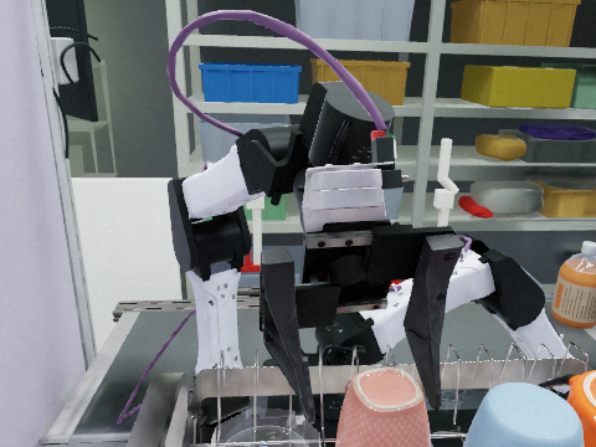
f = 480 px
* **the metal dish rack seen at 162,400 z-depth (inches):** 12.9
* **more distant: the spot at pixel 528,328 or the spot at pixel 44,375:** spot at pixel 44,375
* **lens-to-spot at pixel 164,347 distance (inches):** 32.4
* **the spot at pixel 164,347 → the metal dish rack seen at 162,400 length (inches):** 20.5
